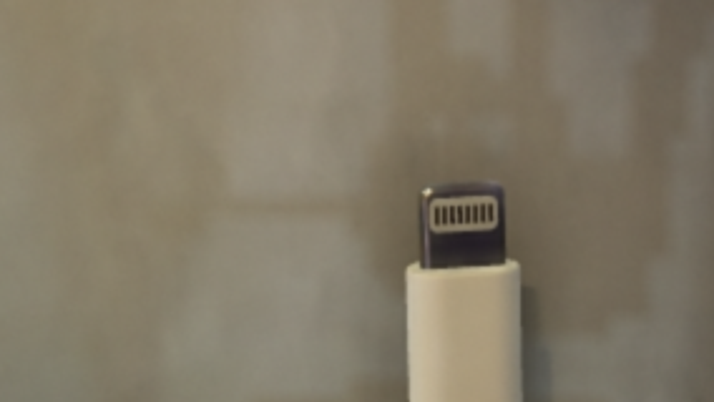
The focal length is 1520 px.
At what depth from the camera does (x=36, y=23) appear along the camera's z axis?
0.492ft

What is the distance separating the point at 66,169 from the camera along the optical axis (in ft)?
0.497

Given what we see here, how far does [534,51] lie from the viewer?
0.150 m

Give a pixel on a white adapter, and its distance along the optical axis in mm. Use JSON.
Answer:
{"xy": [453, 219], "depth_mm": 116}

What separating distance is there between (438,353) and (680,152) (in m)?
0.046

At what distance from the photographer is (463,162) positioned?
0.151 metres

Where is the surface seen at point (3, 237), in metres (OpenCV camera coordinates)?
(-0.036, 0.004, 0.152)

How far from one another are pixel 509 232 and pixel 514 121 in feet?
0.036

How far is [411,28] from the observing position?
0.150 metres

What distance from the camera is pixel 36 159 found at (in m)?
0.152

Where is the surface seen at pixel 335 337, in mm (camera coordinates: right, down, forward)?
(-2, 14, 153)

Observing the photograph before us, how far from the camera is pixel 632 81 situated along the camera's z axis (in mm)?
150

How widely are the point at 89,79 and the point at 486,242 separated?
52mm

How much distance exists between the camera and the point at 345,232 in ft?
0.499
